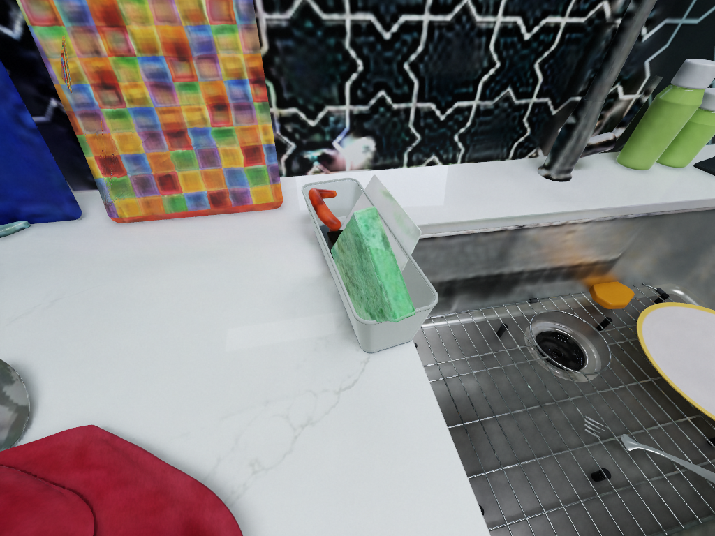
how far away is the sink rack @ (597, 474) from the camera in this shot
In cm, please.
Answer: 40.6
Estimate the camera's range to the green bottle @ (688, 93). In cm, please.
Answer: 47.9
If you stretched a string from the surface at (246, 89) straight to the green bottle @ (688, 93), how long would it be? In cm, please.
Answer: 68.3
What's the camera's distance to the orange-red utensil @ (318, 195)? In cm, please.
Answer: 35.3
If you stretched a string from the surface at (358, 288) straight to the sink rack @ (597, 474), how long would it be? In cm, please.
Answer: 45.1
For the log: distance between the fork @ (698, 470) and the orange-red utensil @ (318, 195)? In cm, please.
Answer: 61.1
